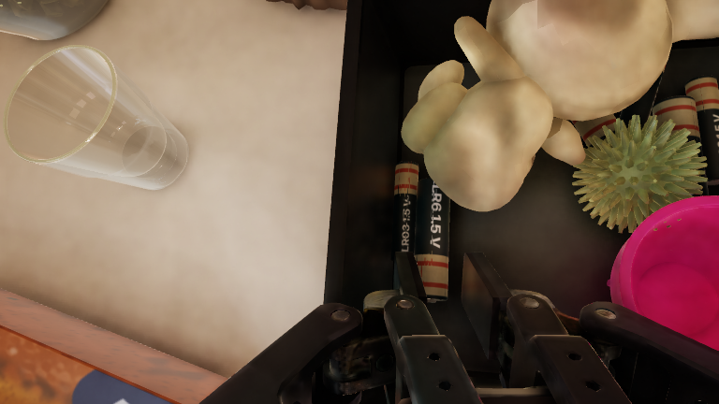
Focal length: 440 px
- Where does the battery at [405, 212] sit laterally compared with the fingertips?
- left by 10 millimetres
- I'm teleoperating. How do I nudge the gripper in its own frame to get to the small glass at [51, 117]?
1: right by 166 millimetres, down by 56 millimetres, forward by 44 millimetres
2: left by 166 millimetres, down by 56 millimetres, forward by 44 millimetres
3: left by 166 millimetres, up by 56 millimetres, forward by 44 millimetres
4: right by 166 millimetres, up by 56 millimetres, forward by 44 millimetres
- 3
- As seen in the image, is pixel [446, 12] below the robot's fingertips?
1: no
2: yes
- 1
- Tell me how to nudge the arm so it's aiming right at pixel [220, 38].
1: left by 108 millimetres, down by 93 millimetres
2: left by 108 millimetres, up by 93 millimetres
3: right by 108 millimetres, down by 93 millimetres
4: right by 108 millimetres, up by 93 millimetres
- 2
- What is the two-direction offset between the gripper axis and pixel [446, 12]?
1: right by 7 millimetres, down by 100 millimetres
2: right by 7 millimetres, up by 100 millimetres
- 2
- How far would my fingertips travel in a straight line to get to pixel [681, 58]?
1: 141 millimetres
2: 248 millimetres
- 1
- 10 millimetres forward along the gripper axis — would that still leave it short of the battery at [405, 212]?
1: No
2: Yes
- 2
